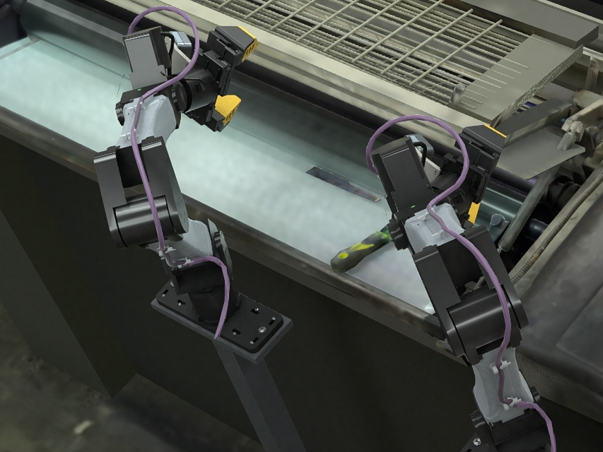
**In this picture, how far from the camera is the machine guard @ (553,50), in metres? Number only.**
3.16

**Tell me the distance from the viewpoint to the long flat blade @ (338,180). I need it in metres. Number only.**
3.39

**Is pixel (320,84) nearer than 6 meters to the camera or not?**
yes

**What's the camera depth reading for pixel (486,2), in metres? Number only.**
3.27

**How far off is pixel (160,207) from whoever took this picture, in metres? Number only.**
2.81

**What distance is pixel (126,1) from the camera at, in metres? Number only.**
3.48

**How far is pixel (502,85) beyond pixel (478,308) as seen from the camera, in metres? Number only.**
0.60

